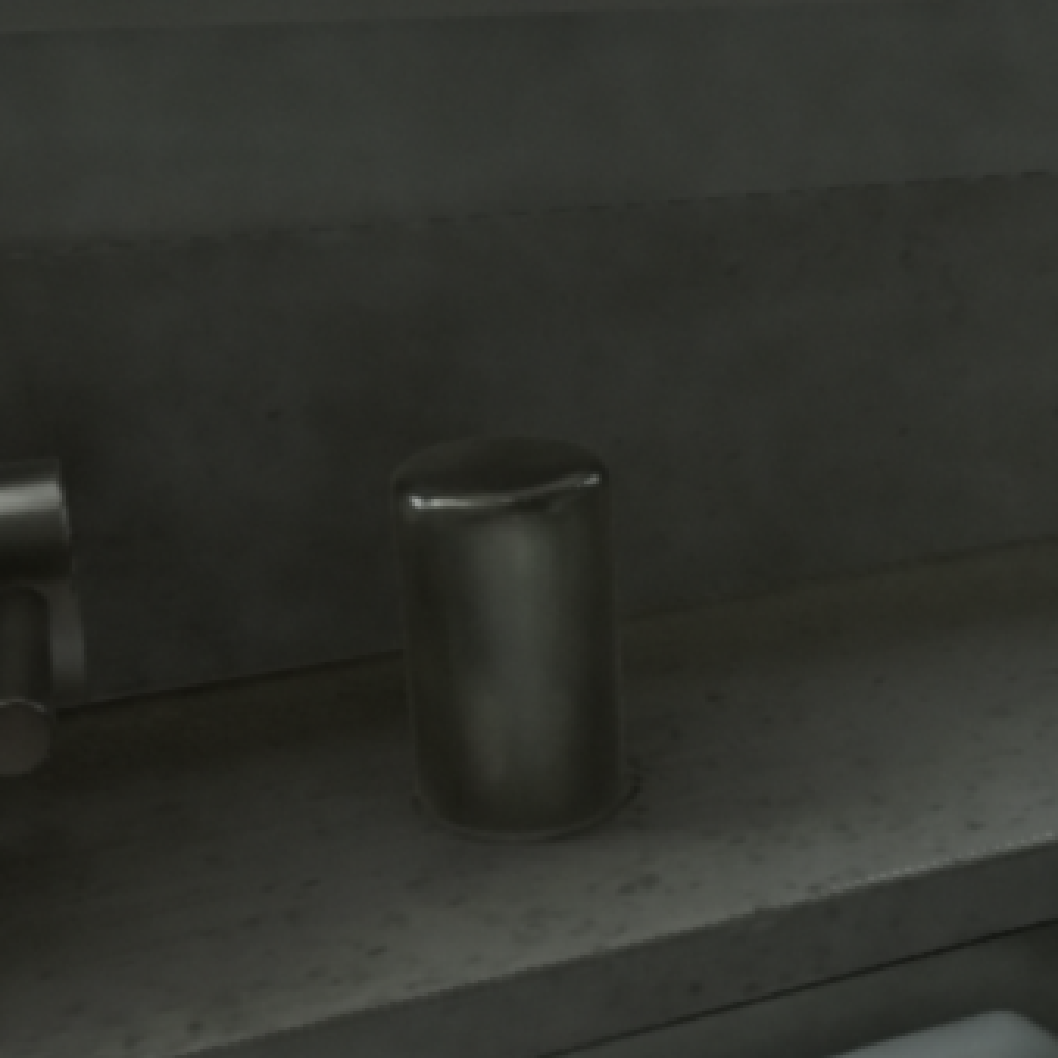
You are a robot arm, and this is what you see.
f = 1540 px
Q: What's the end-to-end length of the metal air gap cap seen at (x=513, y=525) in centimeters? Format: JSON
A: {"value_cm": 7.7}
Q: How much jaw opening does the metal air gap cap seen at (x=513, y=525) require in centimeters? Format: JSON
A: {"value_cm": 4.1}
